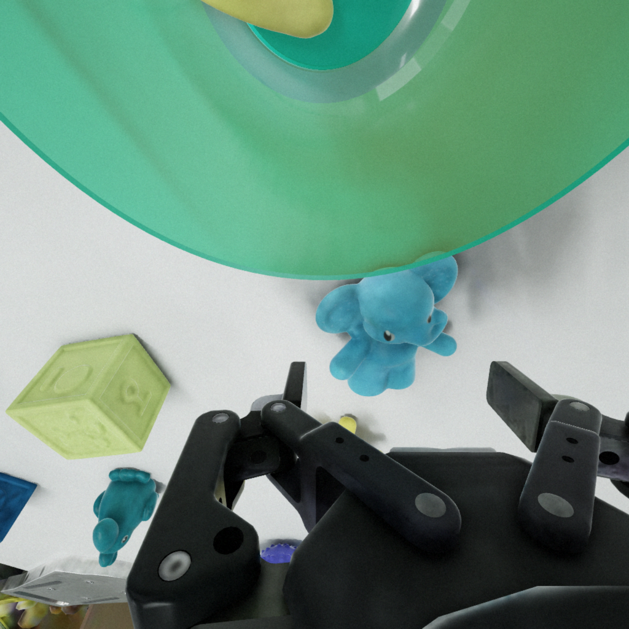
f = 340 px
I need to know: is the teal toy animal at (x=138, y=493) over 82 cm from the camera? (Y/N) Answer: N.
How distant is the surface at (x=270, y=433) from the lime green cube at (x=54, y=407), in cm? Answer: 14.7 cm
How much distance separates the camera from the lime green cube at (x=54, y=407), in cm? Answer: Somewhere near 18.3 cm.
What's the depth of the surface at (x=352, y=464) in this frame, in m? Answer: Looks like 0.080 m.
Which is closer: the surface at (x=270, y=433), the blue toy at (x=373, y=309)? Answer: That's the surface at (x=270, y=433).
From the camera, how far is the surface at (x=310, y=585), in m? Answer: Roughly 0.061 m from the viewpoint.
